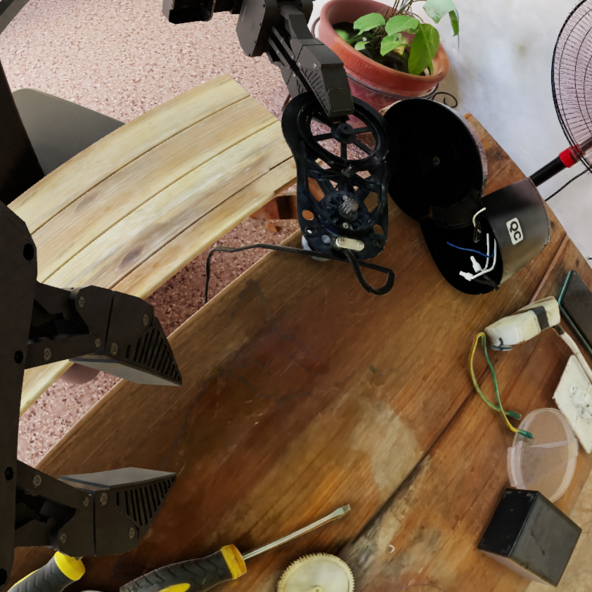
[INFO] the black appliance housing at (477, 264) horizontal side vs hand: right
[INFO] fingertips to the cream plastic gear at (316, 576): 3.1 inches right, 4.8 inches down, 5.0 inches forward
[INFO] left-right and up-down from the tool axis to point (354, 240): 4.3 inches right, 5.4 inches up
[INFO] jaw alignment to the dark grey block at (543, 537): 12.1 inches right, 4.6 inches down
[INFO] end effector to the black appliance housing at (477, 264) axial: 5.0 inches
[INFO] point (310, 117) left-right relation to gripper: right
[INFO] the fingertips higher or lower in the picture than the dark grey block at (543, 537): higher
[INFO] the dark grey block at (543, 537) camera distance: 13.0 inches
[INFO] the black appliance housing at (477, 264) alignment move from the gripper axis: 8.9 inches right, 5.8 inches up
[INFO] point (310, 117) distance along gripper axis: 2.4 inches
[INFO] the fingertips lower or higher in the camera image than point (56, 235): lower
